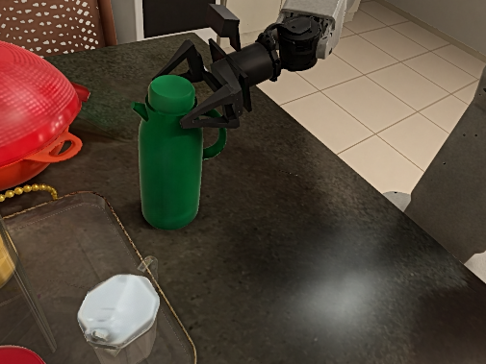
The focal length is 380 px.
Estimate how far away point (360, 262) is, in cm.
67.3
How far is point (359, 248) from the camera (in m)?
0.695
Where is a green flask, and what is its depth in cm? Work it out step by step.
Pixel: (169, 156)
Opposite edges: (138, 164), (215, 156)
Apparent size = sqrt((215 - 138)**2 + (164 - 156)**2) = 77 px
Actual size ~ 11.5 cm
Depth = focal length * actual size / apparent size = 380 * 11.5 / 77 = 56.8 cm
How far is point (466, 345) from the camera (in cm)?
60.1
